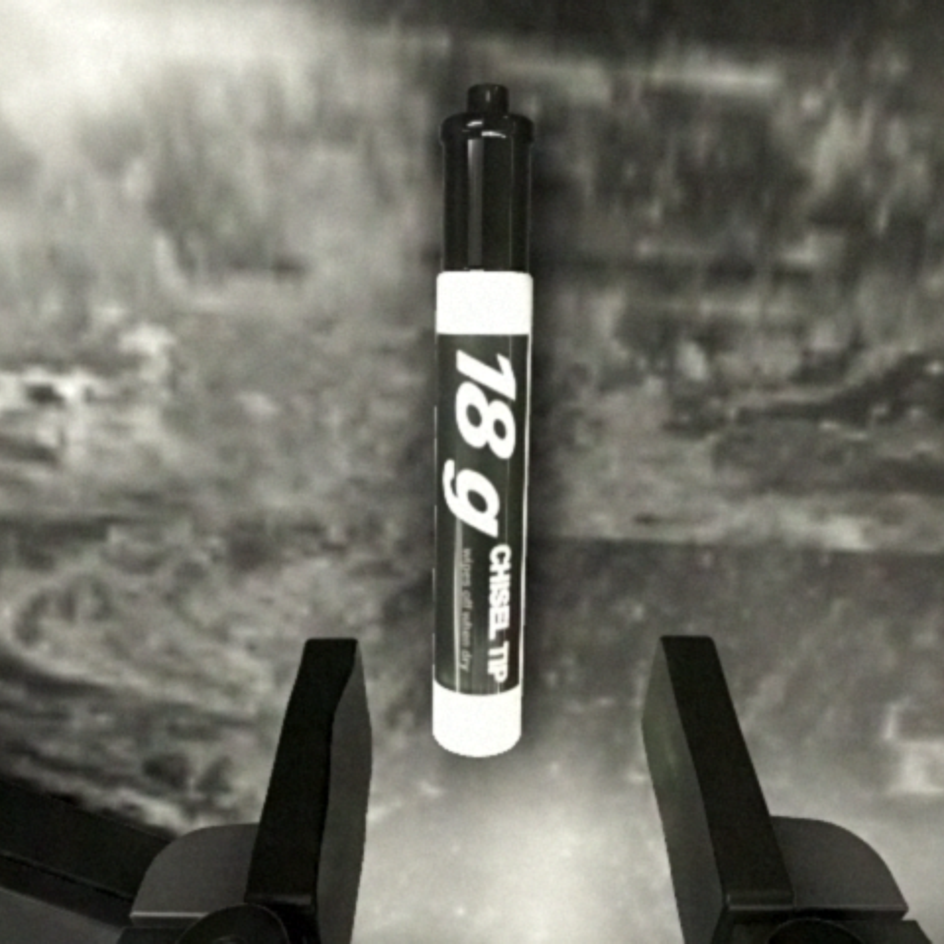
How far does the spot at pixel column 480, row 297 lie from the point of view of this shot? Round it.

Around 13 cm

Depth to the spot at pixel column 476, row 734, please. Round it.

Around 15 cm

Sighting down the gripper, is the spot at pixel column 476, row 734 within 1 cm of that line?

No

